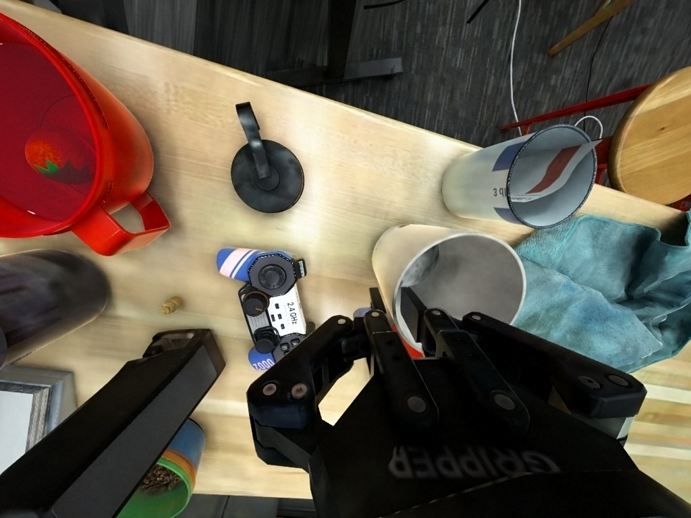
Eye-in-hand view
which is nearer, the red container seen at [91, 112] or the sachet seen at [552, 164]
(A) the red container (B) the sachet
(A)
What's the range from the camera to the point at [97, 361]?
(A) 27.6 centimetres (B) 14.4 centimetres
(A)
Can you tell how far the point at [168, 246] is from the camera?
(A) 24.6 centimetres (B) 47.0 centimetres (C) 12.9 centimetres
(A)
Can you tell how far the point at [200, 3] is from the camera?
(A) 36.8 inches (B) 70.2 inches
(A)
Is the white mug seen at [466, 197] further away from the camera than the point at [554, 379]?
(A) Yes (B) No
(A)
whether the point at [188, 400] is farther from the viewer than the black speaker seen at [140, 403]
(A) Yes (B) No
(A)
